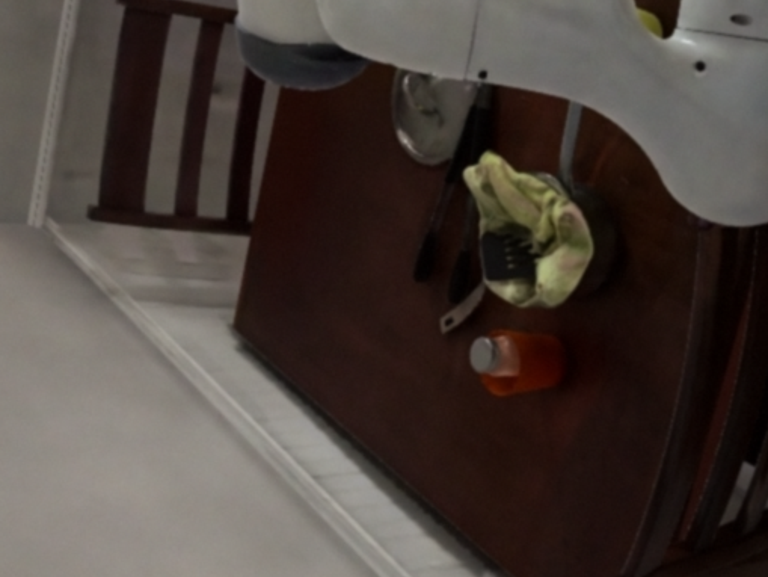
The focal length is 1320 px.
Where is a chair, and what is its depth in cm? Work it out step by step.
Pixel: (147, 56)
Endpoints: (168, 229), (198, 3)
Size in pixels = √((198 - 168)² + (229 - 3)²) = 228 px
Real size ≈ 40.4 cm
Depth = focal length × real size / size in pixels = 1320 × 40.4 / 228 = 233.9 cm
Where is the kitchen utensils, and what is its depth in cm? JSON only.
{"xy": [424, 259], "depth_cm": 181.7}
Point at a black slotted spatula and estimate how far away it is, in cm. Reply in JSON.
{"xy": [495, 272], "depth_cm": 156.2}
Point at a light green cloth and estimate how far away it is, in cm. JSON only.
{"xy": [510, 195], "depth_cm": 153.8}
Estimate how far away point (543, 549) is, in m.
1.610
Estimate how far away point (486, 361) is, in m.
1.549
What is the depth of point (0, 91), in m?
2.547
